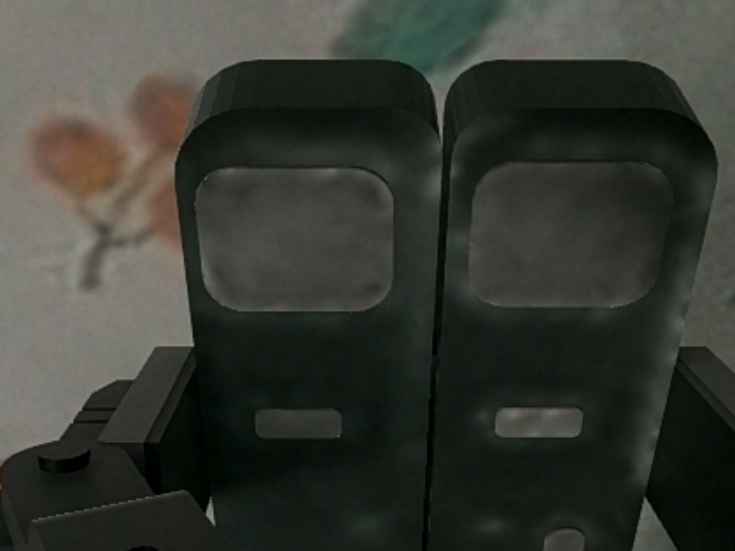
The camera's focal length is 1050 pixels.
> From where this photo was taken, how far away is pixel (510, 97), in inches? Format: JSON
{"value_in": 4.5}
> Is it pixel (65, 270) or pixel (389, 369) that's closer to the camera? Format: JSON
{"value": "pixel (389, 369)"}
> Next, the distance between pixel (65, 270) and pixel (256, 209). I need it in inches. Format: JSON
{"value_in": 5.1}
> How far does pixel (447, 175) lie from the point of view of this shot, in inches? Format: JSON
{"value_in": 4.8}
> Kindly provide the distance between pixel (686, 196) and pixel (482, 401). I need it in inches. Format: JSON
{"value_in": 1.5}
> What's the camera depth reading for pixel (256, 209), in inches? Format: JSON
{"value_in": 4.7}
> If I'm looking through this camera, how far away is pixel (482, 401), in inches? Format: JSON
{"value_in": 5.3}
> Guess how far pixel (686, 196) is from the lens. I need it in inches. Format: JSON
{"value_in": 4.7}
